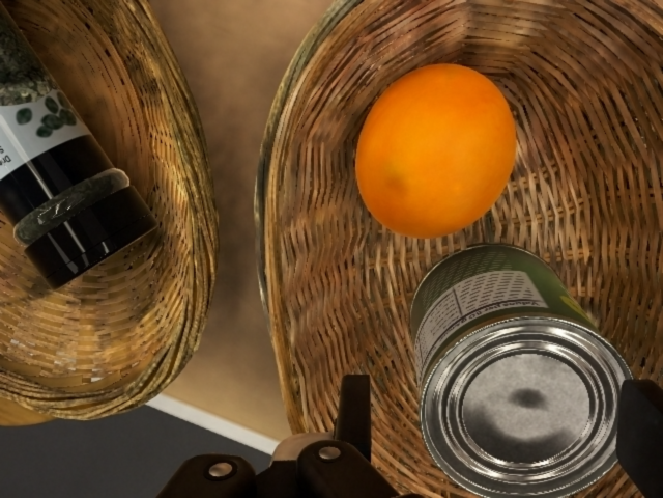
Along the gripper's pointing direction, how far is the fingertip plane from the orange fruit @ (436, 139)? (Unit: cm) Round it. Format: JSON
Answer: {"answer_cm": 5}
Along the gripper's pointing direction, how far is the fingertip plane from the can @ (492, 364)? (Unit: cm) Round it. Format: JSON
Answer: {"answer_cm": 4}
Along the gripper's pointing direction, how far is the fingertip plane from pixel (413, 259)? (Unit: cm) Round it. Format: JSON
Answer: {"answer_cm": 11}
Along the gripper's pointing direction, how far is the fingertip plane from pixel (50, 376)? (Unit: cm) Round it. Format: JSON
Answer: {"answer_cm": 8}
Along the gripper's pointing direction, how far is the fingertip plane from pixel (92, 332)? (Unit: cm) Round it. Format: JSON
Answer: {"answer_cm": 10}
